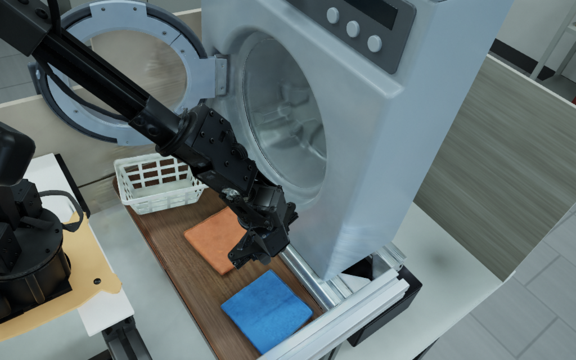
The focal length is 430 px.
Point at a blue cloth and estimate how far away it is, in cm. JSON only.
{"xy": [265, 322], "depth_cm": 63.4}
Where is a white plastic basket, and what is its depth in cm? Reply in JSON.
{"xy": [172, 193], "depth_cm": 71.6}
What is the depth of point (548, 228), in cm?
73.4
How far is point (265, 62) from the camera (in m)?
0.701
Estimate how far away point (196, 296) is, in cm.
65.9
